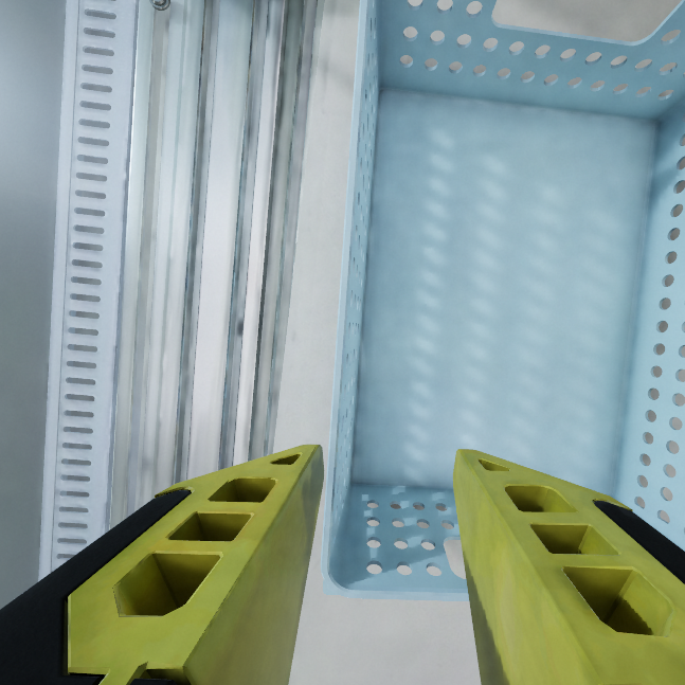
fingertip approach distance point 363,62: 9.3 cm
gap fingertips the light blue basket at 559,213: 21.4 cm
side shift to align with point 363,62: Left 1.1 cm
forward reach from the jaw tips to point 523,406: 11.5 cm
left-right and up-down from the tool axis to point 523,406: Right 9.7 cm / down 6.7 cm
